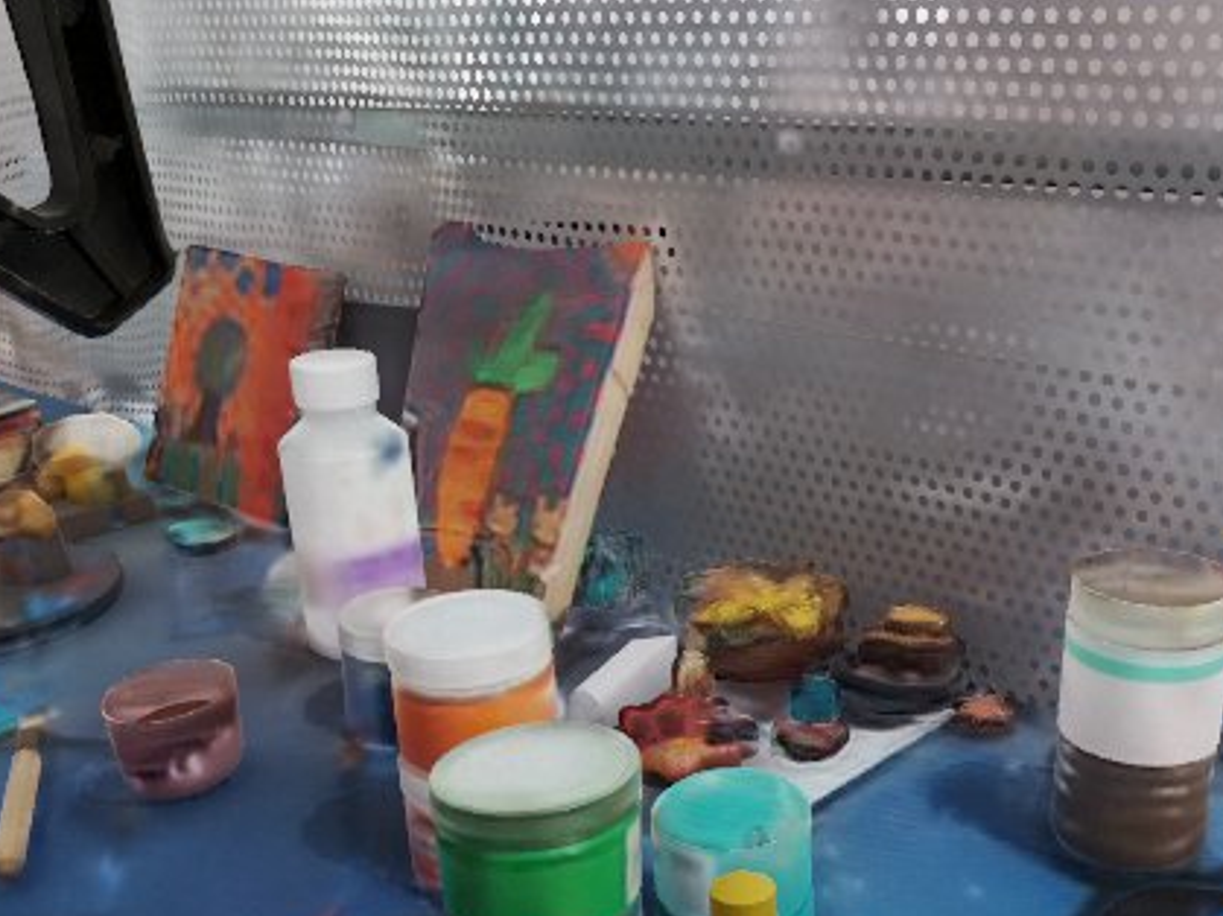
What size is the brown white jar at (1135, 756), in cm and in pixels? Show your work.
Actual size ~ 13.0 cm
Edge pixels: (1123, 871), (1159, 549)
Size in pixels = sqrt((1159 - 1123)**2 + (871 - 549)**2) = 324 px
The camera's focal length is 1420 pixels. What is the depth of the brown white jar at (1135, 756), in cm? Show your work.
Distance from the camera = focal length * actual size / size in pixels = 1420 * 13.0 / 324 = 57.0 cm
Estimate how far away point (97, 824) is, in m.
0.62
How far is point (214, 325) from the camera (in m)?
1.00
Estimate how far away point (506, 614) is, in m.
0.55
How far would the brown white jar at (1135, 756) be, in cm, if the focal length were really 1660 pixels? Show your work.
Distance from the camera = focal length * actual size / size in pixels = 1660 * 13.0 / 324 = 66.6 cm
